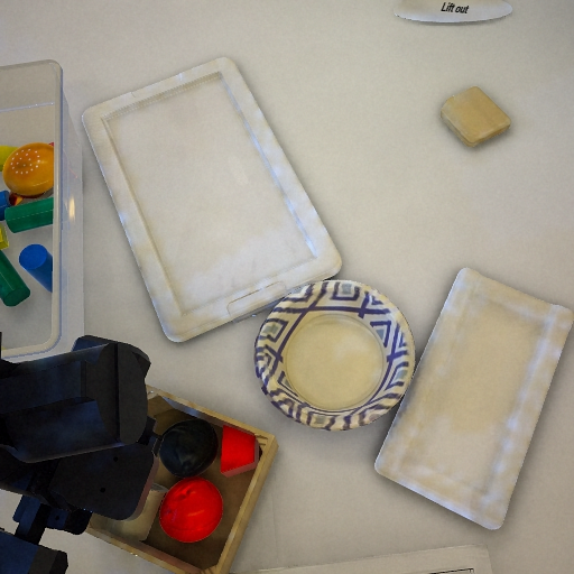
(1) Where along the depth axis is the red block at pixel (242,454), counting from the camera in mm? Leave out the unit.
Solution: 535
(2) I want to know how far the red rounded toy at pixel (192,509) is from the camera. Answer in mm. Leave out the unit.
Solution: 514
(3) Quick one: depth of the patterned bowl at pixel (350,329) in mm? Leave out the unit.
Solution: 618
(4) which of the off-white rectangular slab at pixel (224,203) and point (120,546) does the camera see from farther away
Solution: off-white rectangular slab at pixel (224,203)
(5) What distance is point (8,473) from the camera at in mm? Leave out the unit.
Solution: 355
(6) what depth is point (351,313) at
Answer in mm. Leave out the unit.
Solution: 615
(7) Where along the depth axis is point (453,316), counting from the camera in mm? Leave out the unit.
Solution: 595
